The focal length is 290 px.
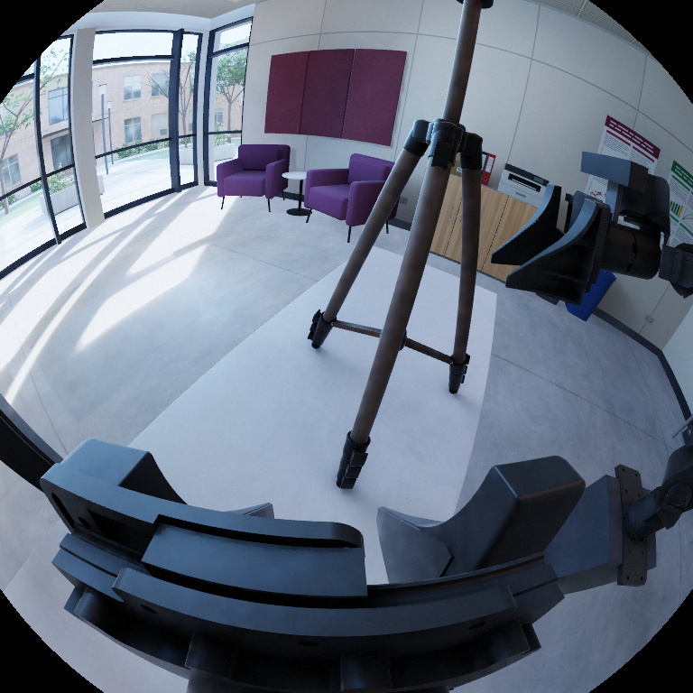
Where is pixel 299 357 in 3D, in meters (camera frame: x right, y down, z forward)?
(-0.079, 0.019, 0.481)

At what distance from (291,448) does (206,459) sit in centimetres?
11.4

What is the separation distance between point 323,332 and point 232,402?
175mm

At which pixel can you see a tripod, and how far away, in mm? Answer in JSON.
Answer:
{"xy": [439, 167], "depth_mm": 179}

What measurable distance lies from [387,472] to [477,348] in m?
0.343

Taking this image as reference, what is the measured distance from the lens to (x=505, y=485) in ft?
0.138

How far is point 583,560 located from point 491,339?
48.0 cm

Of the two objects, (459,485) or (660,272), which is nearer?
(660,272)

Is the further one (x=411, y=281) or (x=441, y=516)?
(x=441, y=516)

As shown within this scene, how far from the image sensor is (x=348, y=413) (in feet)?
1.352

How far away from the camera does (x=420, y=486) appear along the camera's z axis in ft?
1.110

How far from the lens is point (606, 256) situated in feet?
0.653

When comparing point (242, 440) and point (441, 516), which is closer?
point (441, 516)

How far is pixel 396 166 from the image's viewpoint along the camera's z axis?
0.235m

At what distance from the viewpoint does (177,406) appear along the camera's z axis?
0.374 m

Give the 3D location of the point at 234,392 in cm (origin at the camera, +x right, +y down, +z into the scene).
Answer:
(-16.8, 6.9, 41.0)

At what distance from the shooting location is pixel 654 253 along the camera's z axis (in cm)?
17.6

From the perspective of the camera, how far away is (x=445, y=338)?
570 millimetres
